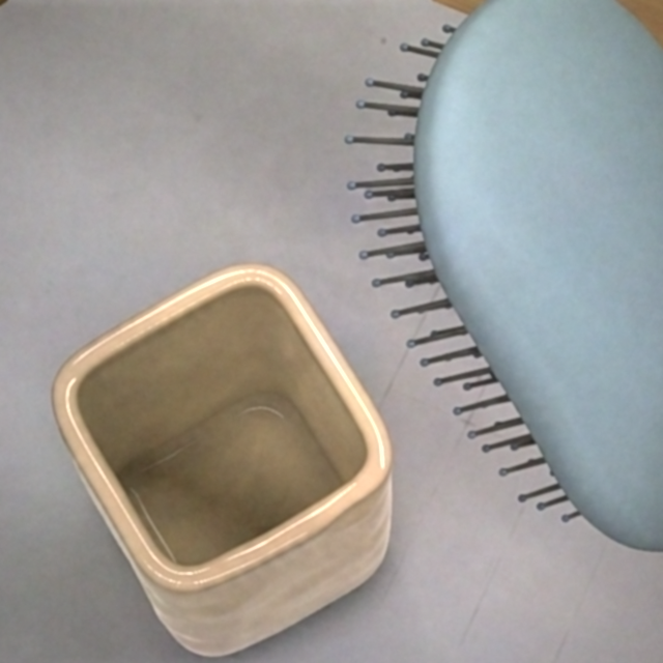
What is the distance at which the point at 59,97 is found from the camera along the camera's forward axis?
644mm

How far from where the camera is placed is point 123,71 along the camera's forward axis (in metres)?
0.647

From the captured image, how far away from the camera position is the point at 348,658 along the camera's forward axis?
0.564m

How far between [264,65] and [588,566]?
0.732ft

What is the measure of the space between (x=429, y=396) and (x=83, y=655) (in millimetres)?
147

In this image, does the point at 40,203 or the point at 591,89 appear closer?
the point at 591,89

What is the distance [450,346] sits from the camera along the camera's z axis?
0.604m

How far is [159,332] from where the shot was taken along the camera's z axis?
49.7cm

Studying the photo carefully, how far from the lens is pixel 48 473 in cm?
58.9

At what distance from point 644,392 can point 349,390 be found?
7.03 inches

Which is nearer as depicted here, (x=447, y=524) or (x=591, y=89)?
(x=591, y=89)

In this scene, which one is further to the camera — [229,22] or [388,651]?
[229,22]

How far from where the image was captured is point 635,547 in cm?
33.0

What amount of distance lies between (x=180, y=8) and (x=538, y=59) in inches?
14.81

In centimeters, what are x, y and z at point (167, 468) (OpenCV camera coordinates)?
(-5.6, 4.7, 58.4)

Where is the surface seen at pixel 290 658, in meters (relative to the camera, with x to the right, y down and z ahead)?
(-0.013, 0.108, 0.564)

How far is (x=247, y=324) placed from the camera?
531 millimetres
